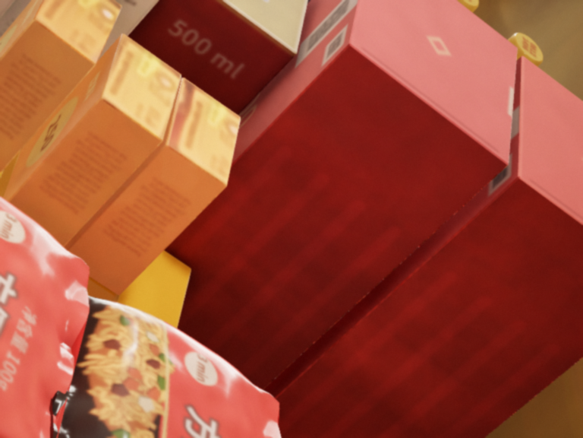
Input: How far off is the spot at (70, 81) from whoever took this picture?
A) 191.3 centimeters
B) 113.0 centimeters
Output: B
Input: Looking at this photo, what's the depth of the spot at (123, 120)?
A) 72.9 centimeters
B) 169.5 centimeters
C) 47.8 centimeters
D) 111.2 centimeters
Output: D
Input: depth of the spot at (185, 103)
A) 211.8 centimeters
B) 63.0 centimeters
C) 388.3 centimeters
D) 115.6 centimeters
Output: D
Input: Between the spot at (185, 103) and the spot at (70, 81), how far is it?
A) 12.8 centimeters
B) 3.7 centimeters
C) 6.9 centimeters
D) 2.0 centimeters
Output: C
